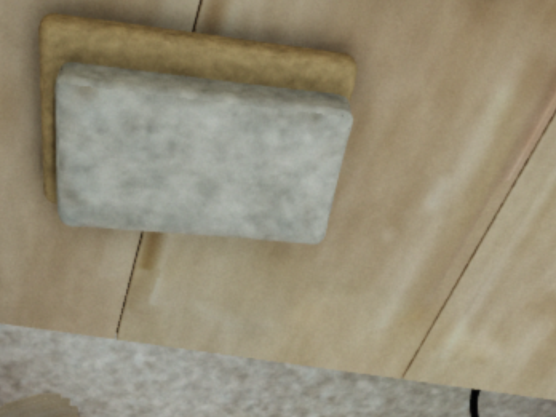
How far does the small kitchen sponge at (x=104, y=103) sit to either side of the jaws? Tell me briefly. Answer: 8.6 centimeters to the left.
Which way and how far, horizontally and vertically, to line the fingers up with the point at (x=253, y=128)? Reply in plain English. Answer: 3.6 centimeters to the left and 2.2 centimeters up, then it's aligned.
Which way is the point at (x=90, y=77) from the gripper, left or right? Tell me briefly. Answer: Left for the point at (x=90, y=77).
